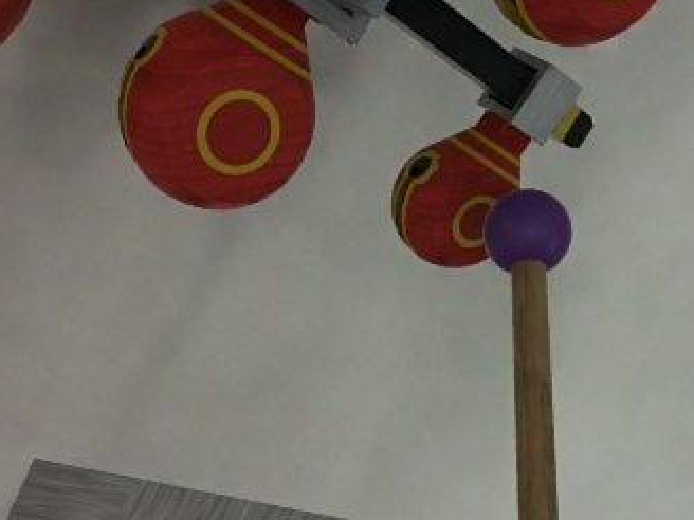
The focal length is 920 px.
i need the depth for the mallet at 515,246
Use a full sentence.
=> The mallet at 515,246 has a depth from the camera of 222 mm.
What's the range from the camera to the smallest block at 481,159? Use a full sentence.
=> Looking through the camera, the smallest block at 481,159 is about 247 mm away.
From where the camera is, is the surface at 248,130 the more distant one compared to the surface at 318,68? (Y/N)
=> N
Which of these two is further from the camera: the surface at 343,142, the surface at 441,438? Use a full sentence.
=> Of the surface at 343,142 and the surface at 441,438, the one with the larger depth is the surface at 441,438.
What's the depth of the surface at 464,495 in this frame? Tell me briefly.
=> The surface at 464,495 is at a depth of 492 mm.
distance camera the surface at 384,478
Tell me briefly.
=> The surface at 384,478 sits 459 mm from the camera.
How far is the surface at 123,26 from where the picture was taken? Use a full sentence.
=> The distance between the lens and the surface at 123,26 is 319 mm.
